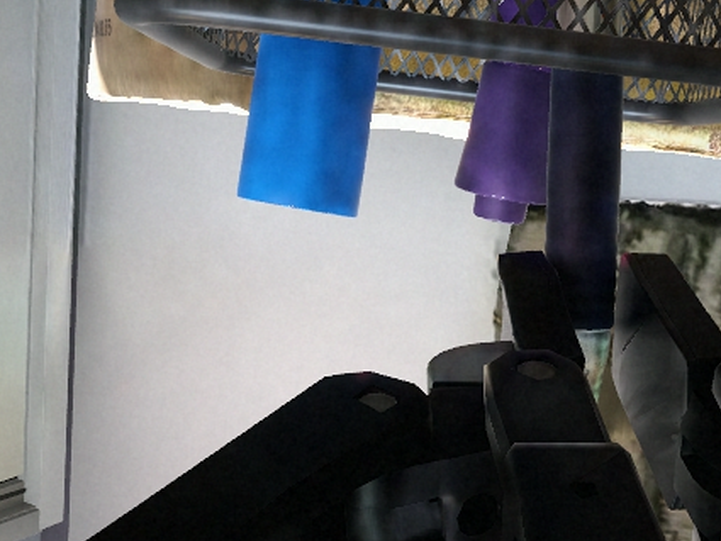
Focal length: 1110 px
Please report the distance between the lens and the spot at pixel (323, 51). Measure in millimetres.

162 mm.

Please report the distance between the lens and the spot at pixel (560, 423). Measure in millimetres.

112 mm.

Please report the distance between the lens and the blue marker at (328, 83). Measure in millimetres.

162 mm.

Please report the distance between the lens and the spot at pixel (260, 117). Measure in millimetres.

165 mm.

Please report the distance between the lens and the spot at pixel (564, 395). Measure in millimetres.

118 mm.

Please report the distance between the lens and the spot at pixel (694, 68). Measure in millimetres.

128 mm.

